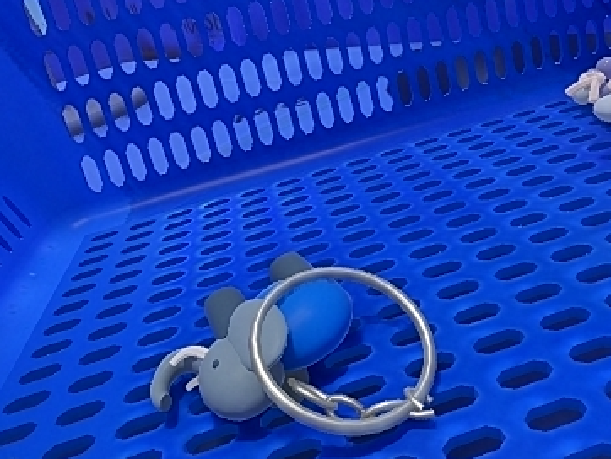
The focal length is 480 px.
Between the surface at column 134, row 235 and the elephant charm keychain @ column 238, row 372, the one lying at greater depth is the surface at column 134, row 235.
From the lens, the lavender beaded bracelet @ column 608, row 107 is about 0.13 m away.
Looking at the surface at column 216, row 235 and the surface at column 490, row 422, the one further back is the surface at column 216, row 235.
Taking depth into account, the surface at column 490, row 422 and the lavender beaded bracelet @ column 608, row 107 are 0.11 m apart.
